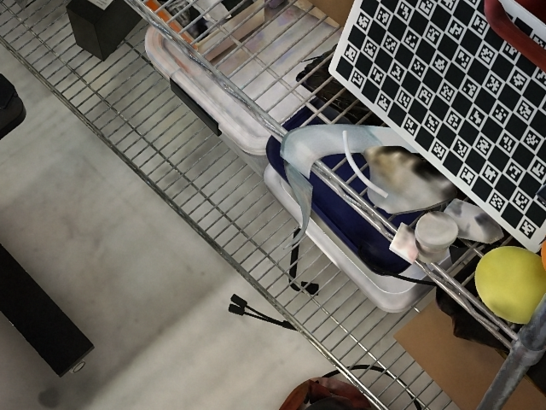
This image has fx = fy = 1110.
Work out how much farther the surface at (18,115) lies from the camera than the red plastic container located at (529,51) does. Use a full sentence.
With the red plastic container located at (529,51) set to zero depth, the surface at (18,115) sits at 7.5 inches.
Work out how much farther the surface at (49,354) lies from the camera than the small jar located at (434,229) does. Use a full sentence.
With the small jar located at (434,229) set to zero depth, the surface at (49,354) sits at 26.2 inches.
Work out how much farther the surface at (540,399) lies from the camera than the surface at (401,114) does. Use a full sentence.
With the surface at (401,114) set to zero depth, the surface at (540,399) sits at 12.9 inches.
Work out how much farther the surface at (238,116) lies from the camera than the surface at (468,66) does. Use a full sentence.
With the surface at (468,66) set to zero depth, the surface at (238,116) sits at 24.9 inches.
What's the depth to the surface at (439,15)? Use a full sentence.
Looking through the camera, the surface at (439,15) is about 41.2 inches away.
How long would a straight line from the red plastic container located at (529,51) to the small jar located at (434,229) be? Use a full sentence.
The real-world distance between the red plastic container located at (529,51) and the small jar located at (434,229) is approximately 8.2 inches.
